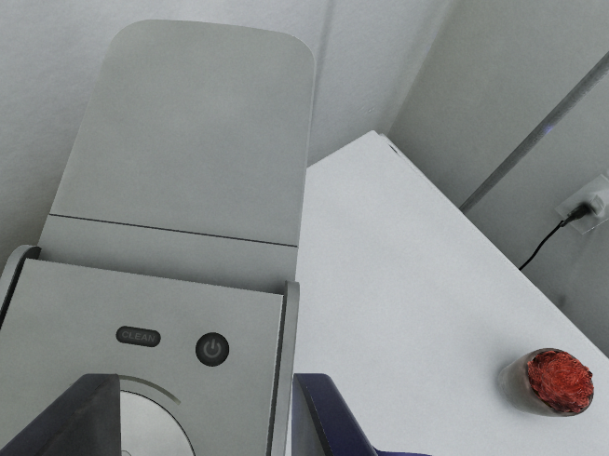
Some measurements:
Distance from camera to the red-topped cup located at (573,391): does it exceed 600mm? Answer yes or no.
No.
I'd like the distance from the camera to the spot at (184,261). Report lengths in millimeters.
170mm.
Figure out whether the spot at (577,107) or the spot at (289,77) is nearer the camera.
The spot at (289,77).
The spot at (423,442) is how far from the camera, in millimeters?
429mm.
Work out which of the spot at (128,0) and the spot at (229,430) is closer to the camera.
The spot at (229,430).
How far from the camera would you say the spot at (505,146) is, in millimeters?
957mm.
